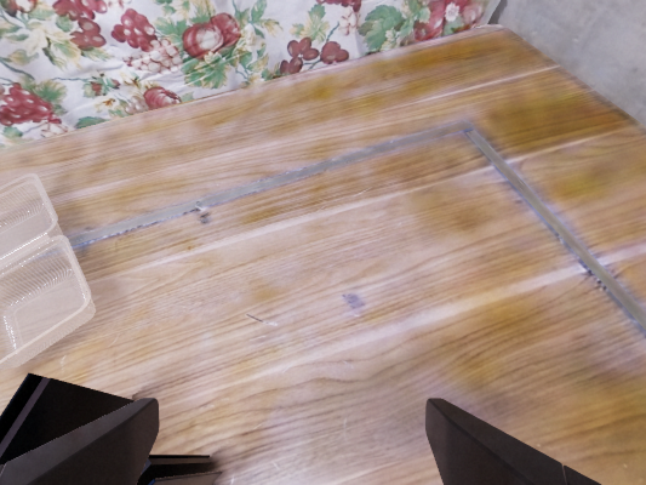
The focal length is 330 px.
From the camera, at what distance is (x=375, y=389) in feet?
1.078

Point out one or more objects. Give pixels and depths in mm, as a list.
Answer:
- clear clamshell container (24, 289): 397 mm

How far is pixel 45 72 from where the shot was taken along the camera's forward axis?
51.6 centimetres

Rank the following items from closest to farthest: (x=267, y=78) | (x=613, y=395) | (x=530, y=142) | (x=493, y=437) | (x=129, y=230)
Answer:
(x=493, y=437)
(x=613, y=395)
(x=129, y=230)
(x=530, y=142)
(x=267, y=78)

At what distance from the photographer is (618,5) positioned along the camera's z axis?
0.502 metres

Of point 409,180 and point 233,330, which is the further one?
point 409,180

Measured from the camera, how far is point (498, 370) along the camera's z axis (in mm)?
334

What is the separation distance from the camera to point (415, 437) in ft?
1.003

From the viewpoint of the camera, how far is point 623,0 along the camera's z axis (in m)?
0.495

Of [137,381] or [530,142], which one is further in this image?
[530,142]

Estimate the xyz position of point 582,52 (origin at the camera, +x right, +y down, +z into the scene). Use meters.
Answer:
(0.427, -0.313, 0.569)

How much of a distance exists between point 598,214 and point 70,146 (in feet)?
2.639

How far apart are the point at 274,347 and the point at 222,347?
0.190 ft

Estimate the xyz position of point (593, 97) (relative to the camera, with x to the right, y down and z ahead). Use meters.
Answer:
(0.427, -0.230, 0.547)

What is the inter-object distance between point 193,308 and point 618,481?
16.73 inches

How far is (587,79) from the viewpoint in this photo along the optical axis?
0.573m

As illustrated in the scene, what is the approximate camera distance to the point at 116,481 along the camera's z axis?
7.2 centimetres

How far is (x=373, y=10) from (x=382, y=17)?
2.6cm
